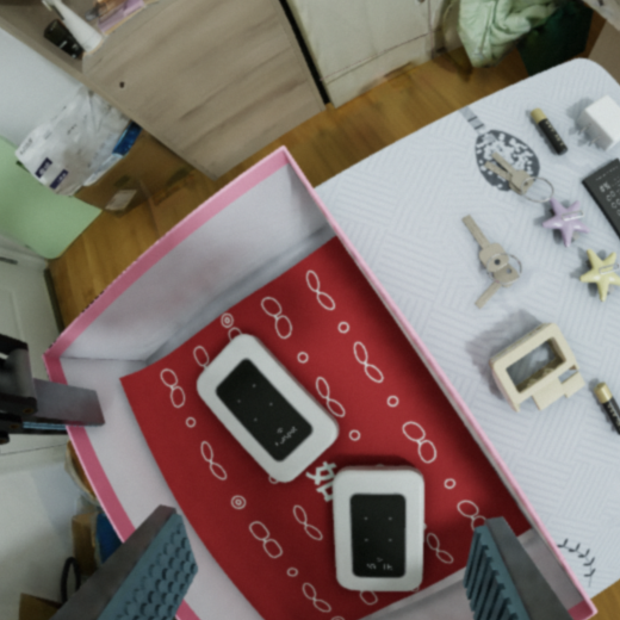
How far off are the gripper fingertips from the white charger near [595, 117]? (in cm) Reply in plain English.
The straight-line distance between the gripper tips and the white charger near [595, 117] is 32.3 cm.

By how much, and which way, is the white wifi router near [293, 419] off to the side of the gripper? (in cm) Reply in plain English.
The lateral move that lines the hand up with the white wifi router near [293, 419] is 3.3 cm to the left.

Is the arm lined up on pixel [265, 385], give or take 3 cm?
no

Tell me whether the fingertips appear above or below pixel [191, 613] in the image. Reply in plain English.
In the image, the fingertips are above pixel [191, 613].

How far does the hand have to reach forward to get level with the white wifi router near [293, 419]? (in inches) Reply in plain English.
The forward offset of the white wifi router near [293, 419] from the gripper's fingertips along the gripper's axis is 5.2 in.

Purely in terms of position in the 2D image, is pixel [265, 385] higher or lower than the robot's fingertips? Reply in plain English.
Pixel [265, 385] is higher in the 2D image.

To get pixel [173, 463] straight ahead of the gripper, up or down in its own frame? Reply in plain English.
To aim directly at pixel [173, 463], the end effector must shift, in its own frame, down.

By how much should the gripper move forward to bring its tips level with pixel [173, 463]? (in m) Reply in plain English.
The gripper's remaining advance to be level with pixel [173, 463] is 0.126 m.

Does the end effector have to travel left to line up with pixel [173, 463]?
yes

